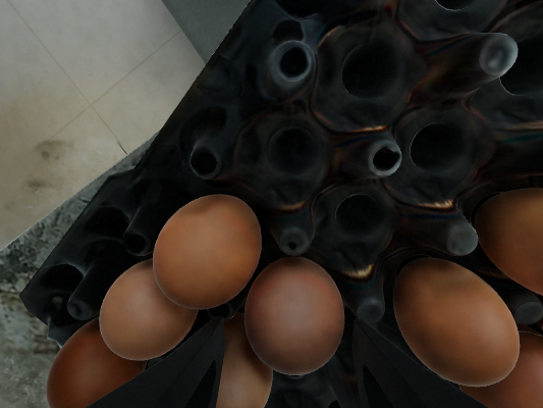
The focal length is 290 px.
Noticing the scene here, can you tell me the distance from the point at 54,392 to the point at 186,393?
8.3 centimetres

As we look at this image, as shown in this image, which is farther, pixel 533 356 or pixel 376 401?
pixel 533 356

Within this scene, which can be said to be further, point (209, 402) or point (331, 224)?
point (331, 224)

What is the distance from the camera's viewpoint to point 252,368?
11.7cm

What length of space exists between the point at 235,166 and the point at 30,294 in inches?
5.48

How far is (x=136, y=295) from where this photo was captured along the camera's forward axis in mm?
105

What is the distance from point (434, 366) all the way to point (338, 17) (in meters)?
0.134

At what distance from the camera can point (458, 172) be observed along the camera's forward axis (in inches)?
4.92

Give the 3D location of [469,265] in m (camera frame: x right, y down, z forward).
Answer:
(0.093, 0.029, 0.135)

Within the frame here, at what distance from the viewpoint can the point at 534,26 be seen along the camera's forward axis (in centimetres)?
10.7

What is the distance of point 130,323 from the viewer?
10.1 cm

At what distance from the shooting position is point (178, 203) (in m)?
0.133

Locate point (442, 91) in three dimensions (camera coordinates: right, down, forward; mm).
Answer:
(65, -43, 108)

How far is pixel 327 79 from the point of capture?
0.377 ft

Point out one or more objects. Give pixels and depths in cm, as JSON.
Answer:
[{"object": "egg", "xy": [466, 344], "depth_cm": 9.5}]

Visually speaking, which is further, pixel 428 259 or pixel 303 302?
pixel 428 259

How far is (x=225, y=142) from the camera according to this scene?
0.109 meters
